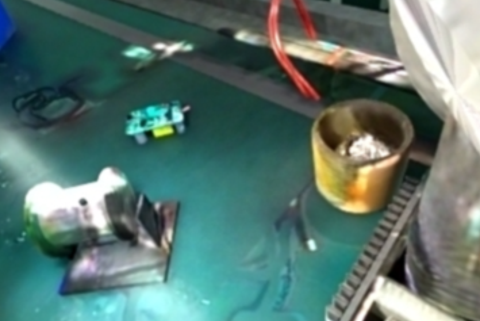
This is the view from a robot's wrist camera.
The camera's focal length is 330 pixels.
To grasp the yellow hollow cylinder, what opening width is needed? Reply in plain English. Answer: I'd say 72 mm.
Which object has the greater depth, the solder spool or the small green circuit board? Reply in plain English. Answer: The small green circuit board, it's more distant.
